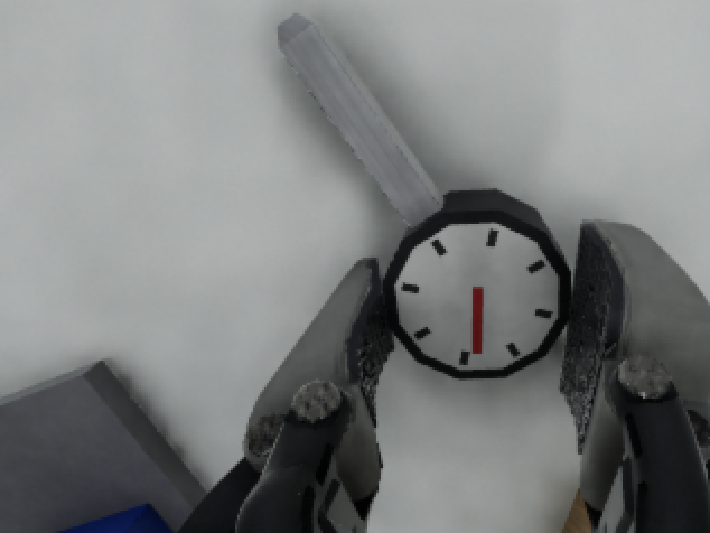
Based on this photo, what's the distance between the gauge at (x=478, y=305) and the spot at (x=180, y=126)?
approx 8.7 centimeters
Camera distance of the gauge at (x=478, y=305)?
I'd estimate 11.1 centimeters.
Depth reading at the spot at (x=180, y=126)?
13.7 centimeters, roughly.
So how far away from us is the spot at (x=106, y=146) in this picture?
About 14.4 centimeters.
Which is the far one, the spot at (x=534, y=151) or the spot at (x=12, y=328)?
The spot at (x=12, y=328) is further away.
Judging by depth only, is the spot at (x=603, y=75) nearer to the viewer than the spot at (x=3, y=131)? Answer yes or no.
Yes
